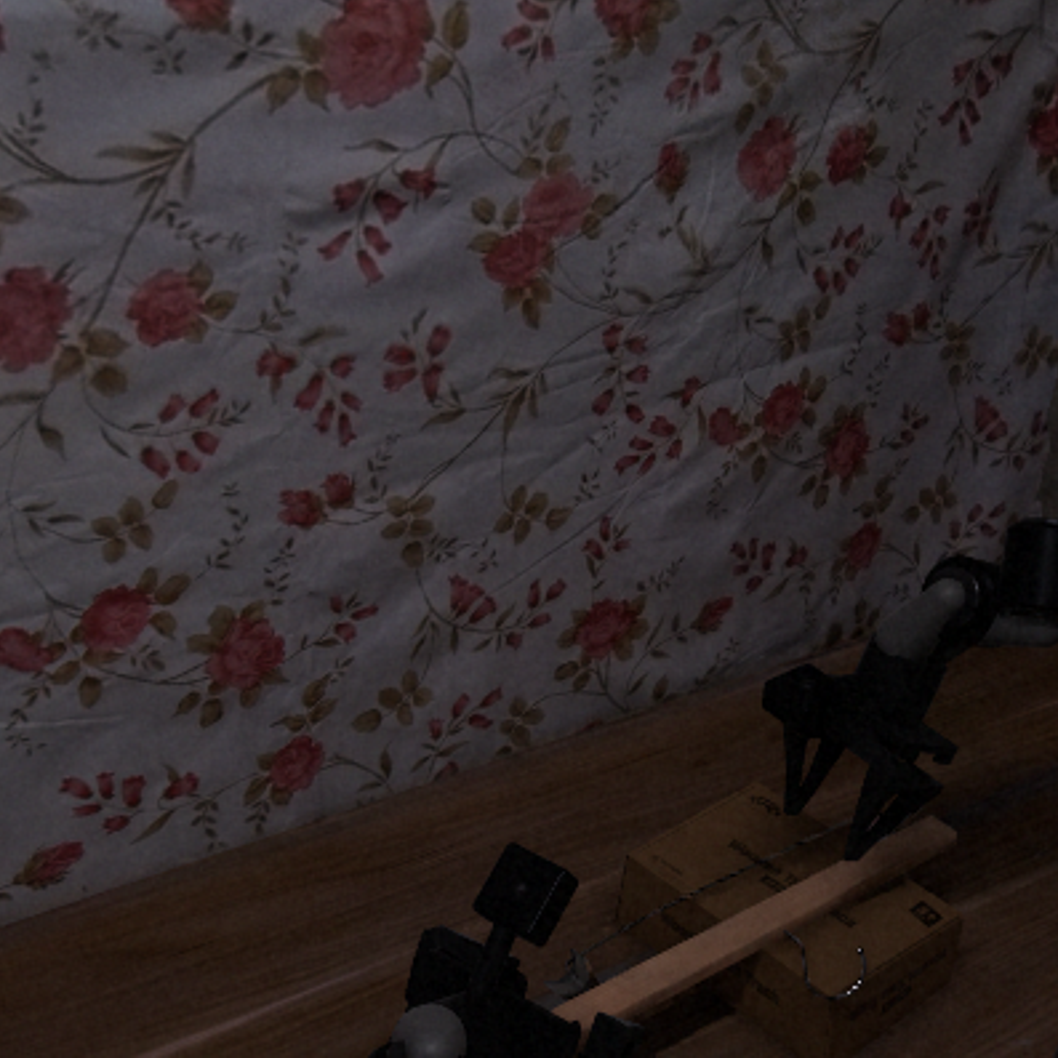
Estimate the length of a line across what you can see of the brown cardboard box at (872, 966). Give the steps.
Physical size ≈ 16.7 cm
Edges: (760, 1027), (964, 918)
Size in the image = √((964 - 760)² + (1027 - 918)²) = 231 px
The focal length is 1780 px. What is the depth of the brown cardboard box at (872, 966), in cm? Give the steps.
Distance = focal length × physical size / size in the image = 1780 × 16.7 / 231 = 128.7 cm
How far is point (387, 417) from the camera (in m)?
1.296
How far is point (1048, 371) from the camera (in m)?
1.779
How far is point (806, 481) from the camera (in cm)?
163.1
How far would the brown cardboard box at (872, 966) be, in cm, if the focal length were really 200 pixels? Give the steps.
Distance = focal length × physical size / size in the image = 200 × 16.7 / 231 = 14.5 cm
